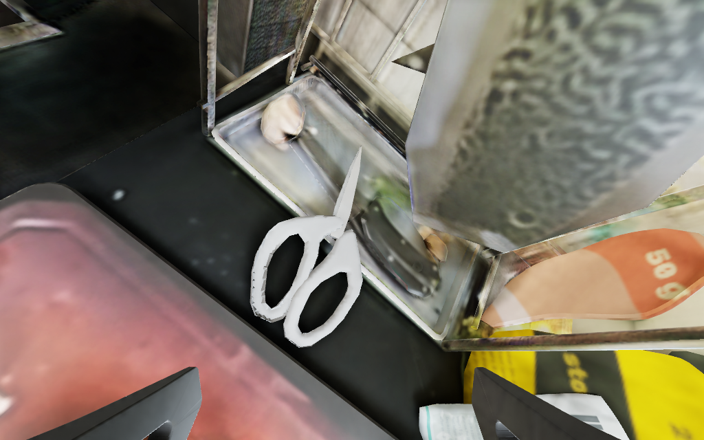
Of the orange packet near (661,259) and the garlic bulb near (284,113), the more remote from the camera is the garlic bulb.
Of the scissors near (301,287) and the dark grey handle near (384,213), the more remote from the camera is the dark grey handle.
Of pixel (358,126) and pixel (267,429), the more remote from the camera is pixel (358,126).
